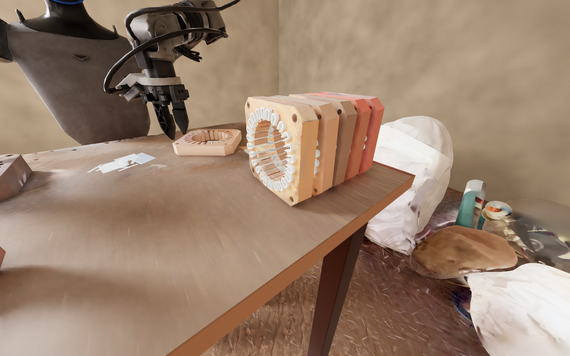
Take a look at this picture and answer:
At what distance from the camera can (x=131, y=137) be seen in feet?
1.807

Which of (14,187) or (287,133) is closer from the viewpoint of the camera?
(287,133)

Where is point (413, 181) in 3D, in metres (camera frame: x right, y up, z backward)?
(0.717, -0.021, -1.054)

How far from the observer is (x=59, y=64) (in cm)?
39.5

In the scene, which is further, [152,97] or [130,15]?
[152,97]

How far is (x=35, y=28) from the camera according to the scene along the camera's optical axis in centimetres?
37.5

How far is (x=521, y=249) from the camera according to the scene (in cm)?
112.8

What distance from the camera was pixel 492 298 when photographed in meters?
0.771

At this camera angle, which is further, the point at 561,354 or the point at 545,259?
the point at 545,259

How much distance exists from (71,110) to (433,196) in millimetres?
1678

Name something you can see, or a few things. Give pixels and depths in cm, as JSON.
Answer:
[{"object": "teal white cylinder", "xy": [471, 204], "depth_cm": 122.5}, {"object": "empty stator core", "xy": [229, 143], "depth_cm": 41.6}]

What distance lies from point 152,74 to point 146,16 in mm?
82

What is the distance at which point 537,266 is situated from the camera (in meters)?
0.874

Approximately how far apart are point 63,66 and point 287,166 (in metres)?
0.546

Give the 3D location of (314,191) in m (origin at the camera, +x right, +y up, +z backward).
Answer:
(0.043, -0.019, -0.278)

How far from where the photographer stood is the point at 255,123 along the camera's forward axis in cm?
26.9

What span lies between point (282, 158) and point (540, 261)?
65.97 inches

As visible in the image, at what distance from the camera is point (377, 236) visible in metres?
1.233
